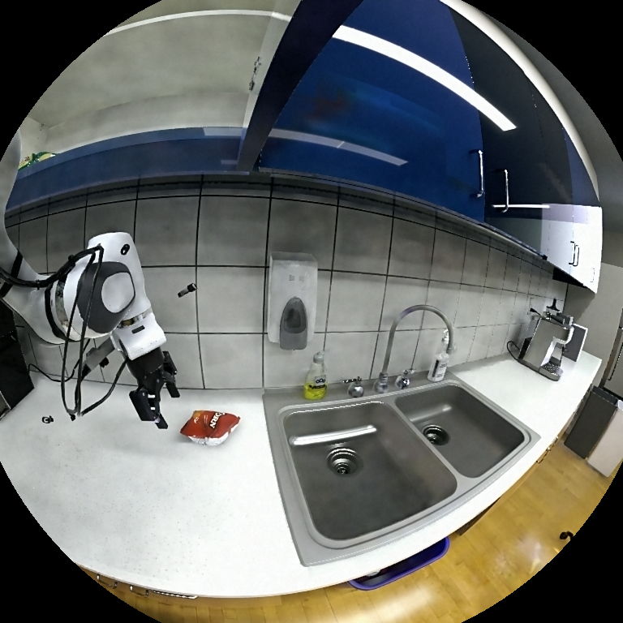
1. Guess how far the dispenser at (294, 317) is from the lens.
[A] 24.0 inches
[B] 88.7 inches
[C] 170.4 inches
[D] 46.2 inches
A
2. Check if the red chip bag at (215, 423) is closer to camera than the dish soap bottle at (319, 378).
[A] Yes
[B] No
A
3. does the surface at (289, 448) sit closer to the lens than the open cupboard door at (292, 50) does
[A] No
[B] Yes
A
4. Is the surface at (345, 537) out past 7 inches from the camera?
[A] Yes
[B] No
A
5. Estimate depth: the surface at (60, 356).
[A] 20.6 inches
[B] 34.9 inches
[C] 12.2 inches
A
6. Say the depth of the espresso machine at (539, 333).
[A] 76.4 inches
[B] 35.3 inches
B
